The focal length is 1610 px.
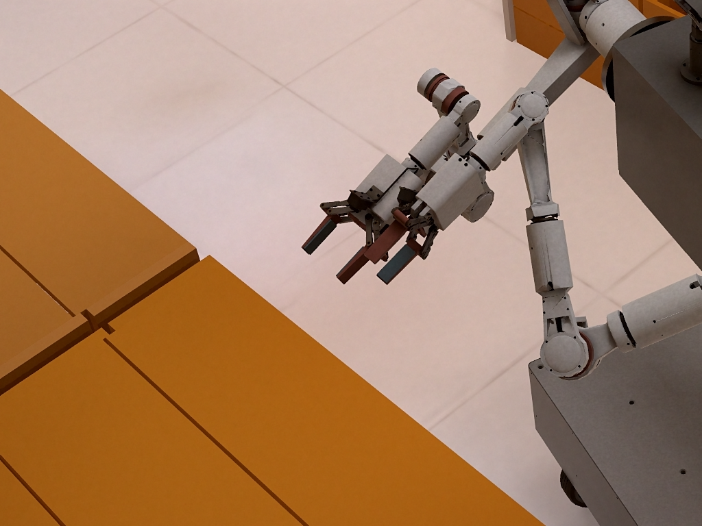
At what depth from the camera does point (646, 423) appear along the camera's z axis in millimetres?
2999

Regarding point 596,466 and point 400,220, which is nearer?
point 400,220

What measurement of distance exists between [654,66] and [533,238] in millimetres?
391

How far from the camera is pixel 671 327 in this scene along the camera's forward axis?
87.71 inches

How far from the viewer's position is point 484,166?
2.220 meters

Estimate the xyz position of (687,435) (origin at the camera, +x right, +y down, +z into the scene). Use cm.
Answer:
(62.0, 31.7, 296.6)

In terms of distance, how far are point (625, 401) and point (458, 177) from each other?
39.89 inches

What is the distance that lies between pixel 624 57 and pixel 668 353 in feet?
2.709

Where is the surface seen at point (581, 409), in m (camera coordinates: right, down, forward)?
(0.436, 0.278, 3.046)

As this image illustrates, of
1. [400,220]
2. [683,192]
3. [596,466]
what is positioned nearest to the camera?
[400,220]

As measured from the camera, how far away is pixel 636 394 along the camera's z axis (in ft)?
10.014

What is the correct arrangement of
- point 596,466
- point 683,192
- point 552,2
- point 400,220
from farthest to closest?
point 596,466 > point 552,2 > point 683,192 > point 400,220

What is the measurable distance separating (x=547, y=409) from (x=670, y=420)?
25.0cm

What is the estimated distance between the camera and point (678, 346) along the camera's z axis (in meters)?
3.120

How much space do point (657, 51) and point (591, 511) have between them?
3.343ft

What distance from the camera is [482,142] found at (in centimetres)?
222.0

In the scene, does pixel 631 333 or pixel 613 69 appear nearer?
pixel 631 333

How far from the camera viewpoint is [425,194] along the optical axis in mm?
2185

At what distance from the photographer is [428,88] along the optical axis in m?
2.405

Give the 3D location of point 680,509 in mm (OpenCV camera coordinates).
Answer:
(583, 438, 2853)

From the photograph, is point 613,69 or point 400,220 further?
point 613,69

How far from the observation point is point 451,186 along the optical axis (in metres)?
2.180

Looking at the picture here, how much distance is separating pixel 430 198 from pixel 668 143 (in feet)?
1.523
